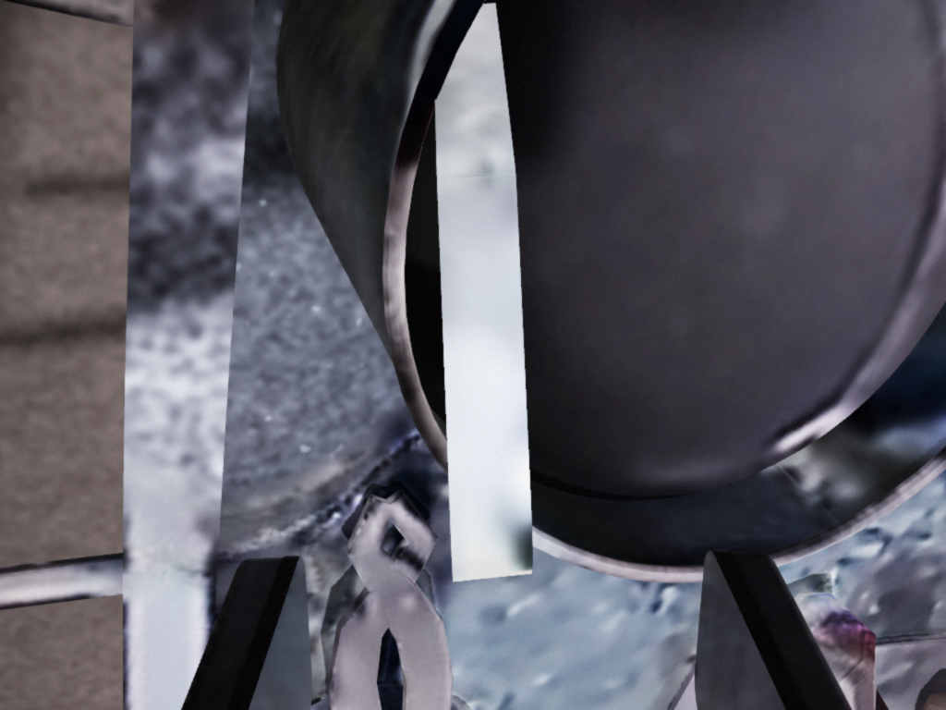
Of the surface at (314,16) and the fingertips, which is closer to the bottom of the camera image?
The fingertips are closer to the bottom edge than the surface at (314,16).
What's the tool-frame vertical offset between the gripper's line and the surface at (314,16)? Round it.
Go 7 centimetres up.
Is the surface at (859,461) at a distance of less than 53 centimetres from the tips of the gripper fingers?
Yep.
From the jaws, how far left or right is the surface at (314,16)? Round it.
5 centimetres to the left, approximately.
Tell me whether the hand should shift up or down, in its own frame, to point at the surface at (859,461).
In the tool frame, pointing straight at the surface at (859,461) requires the gripper to move down.
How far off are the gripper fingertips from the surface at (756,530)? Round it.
approx 19 centimetres
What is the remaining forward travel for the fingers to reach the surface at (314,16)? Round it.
21 centimetres forward.
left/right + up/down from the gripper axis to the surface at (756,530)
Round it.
Go 8 centimetres to the right and 8 centimetres down.
